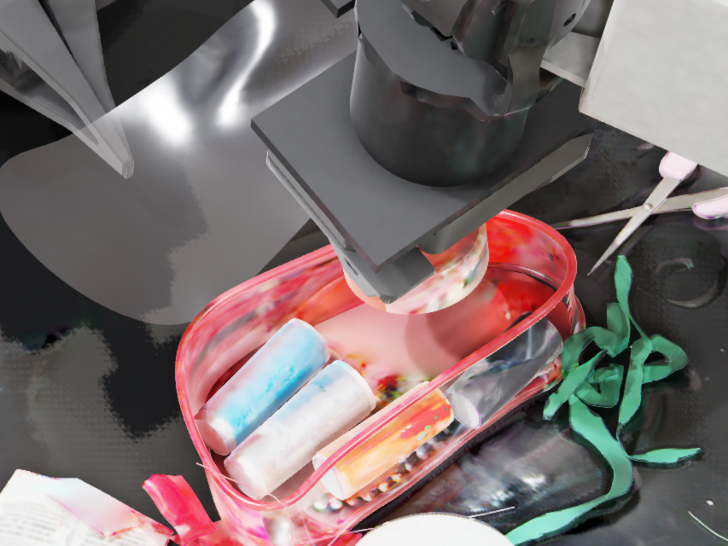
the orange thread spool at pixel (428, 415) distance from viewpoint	995 millimeters
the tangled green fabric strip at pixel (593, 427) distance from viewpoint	1012 millimeters
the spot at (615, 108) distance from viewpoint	810 millimeters
